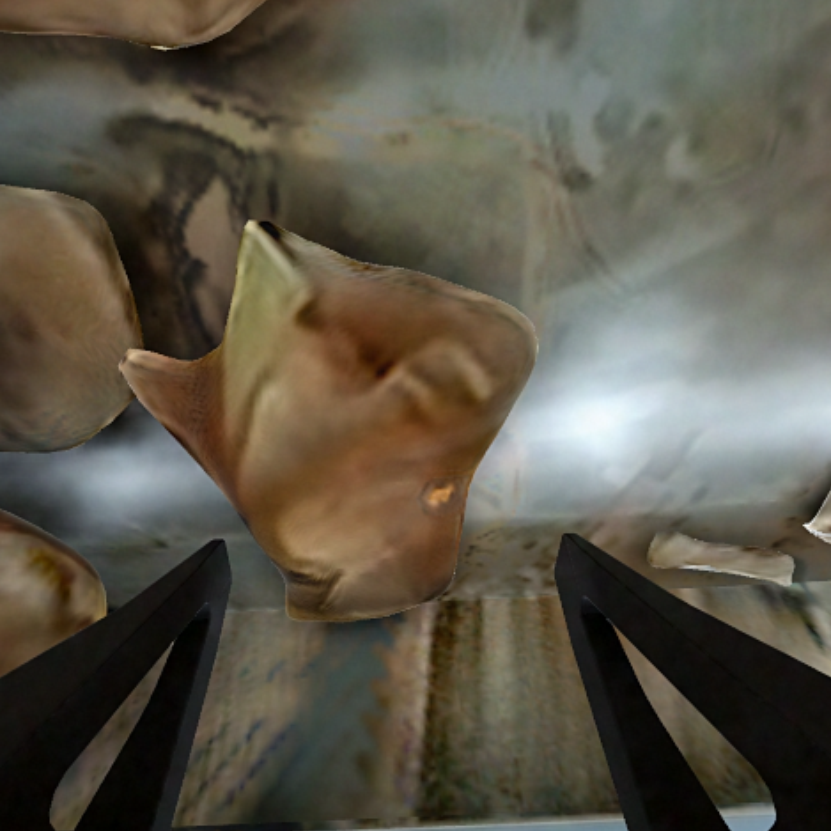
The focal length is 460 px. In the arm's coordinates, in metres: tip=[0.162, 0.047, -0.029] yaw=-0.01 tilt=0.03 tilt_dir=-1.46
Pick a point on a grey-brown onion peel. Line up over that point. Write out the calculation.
Grey-brown onion peel: pixel (41, 296)
Where the gripper would land: (389, 499)
Offset right in the picture ~ -0.076 m
Offset up in the picture ~ 0.061 m
Picture right, in the arm's axes = (cos(yaw), sin(yaw)) = (cos(-0.01), sin(-0.01)) = (1.000, -0.010)
Picture up, in the arm's axes = (-sin(yaw), cos(yaw)) = (0.010, 1.000)
Move = offset right * picture right + offset up * picture up = -0.076 * (1.000, -0.010) + 0.061 * (0.010, 1.000) = (-0.075, 0.062) m
Target = tip + move = (0.162, 0.047) + (-0.075, 0.062) = (0.087, 0.109) m
Distance to move = sqrt((-0.075)**2 + 0.062**2) = 0.097 m
Lined up to begin with (within 0.02 m)? 0.097 >= 0.02, so no
